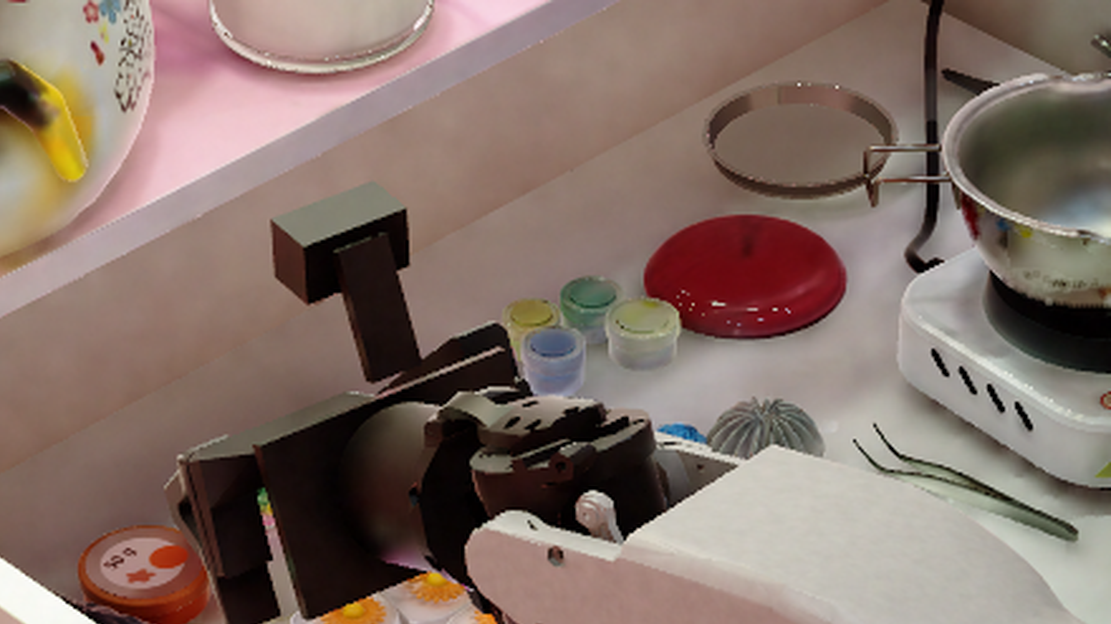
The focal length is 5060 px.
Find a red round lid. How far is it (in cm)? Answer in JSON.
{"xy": [758, 261], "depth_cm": 243.4}
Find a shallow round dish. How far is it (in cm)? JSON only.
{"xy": [766, 157], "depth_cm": 253.1}
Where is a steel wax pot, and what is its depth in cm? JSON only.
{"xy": [1036, 130], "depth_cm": 234.2}
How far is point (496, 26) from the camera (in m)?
2.110
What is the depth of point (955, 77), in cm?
257.4
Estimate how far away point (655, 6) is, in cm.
252.5
